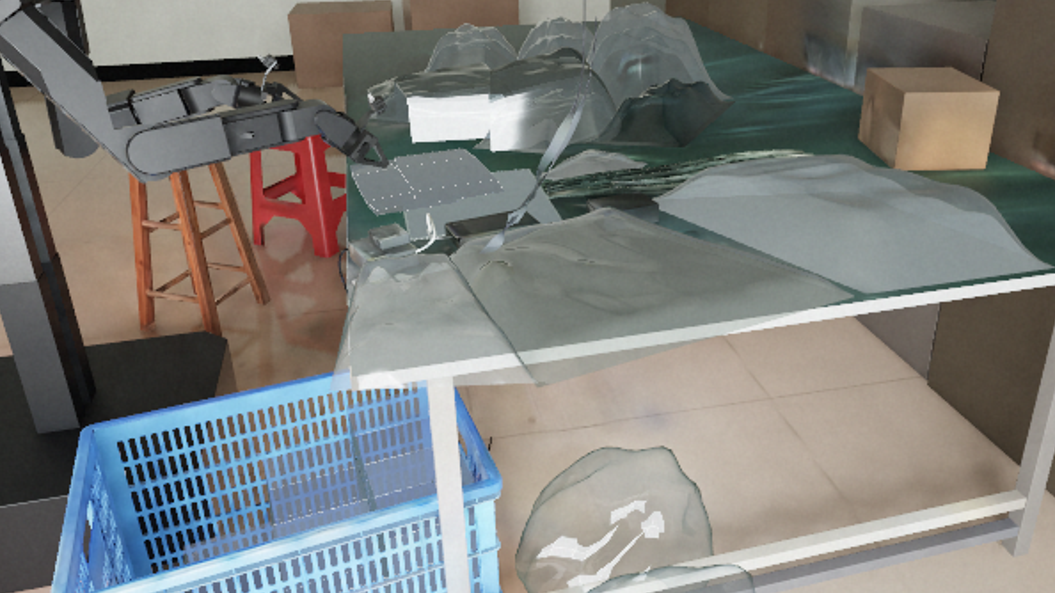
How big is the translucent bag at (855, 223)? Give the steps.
Actual span ≈ 58.8 cm
Edge pixels: (689, 179), (1032, 271)
Apparent span = √((1032 - 689)² + (271 - 179)²) = 355 px
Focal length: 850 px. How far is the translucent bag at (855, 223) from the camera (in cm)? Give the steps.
Distance = focal length × actual span / apparent span = 850 × 58.8 / 355 = 140.8 cm
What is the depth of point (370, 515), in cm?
134.4
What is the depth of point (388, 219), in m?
1.574
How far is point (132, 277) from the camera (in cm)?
301.6
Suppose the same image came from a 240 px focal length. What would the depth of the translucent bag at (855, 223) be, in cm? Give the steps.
Distance = focal length × actual span / apparent span = 240 × 58.8 / 355 = 39.8 cm
